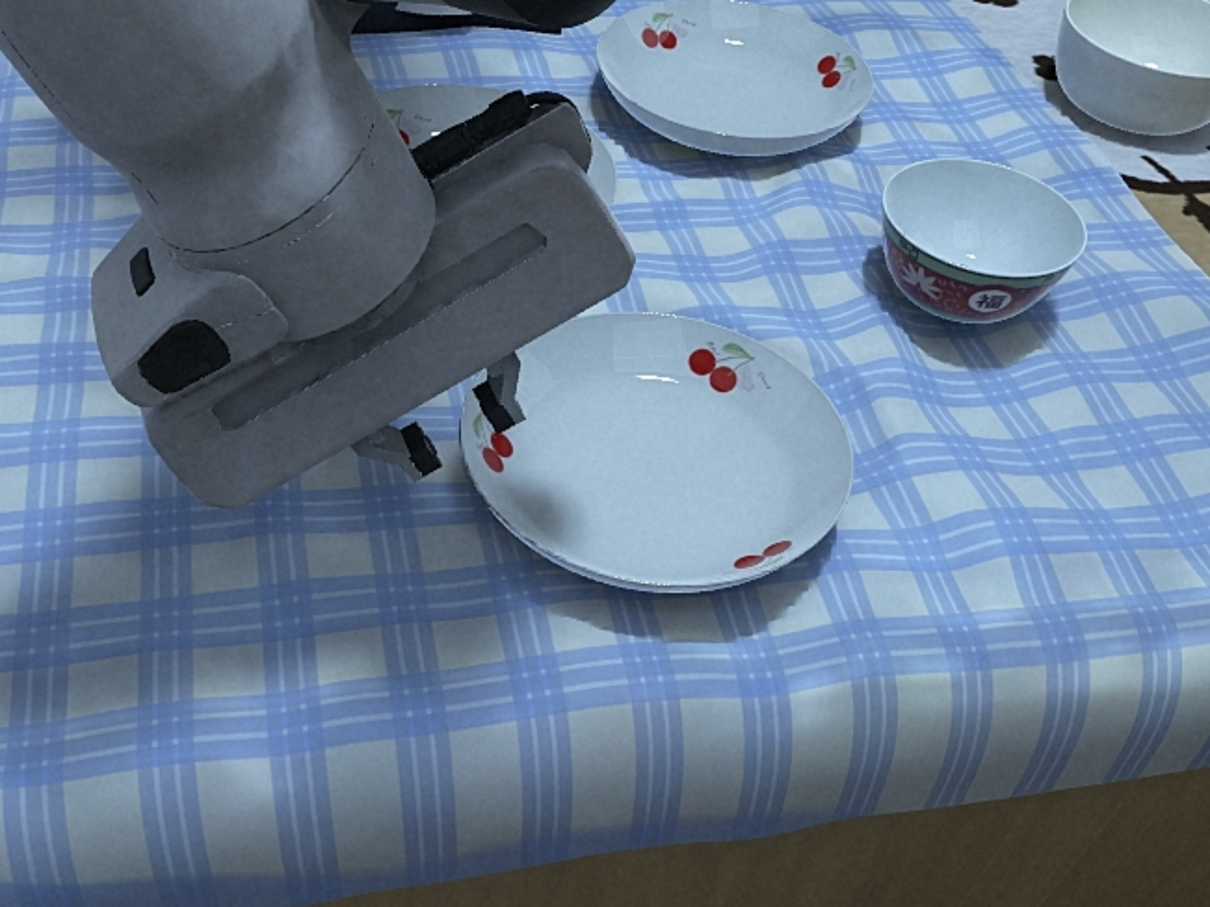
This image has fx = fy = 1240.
Does a 0.09 m opening suffice to grasp the red patterned bowl at (x=948, y=246) across its width?
No.
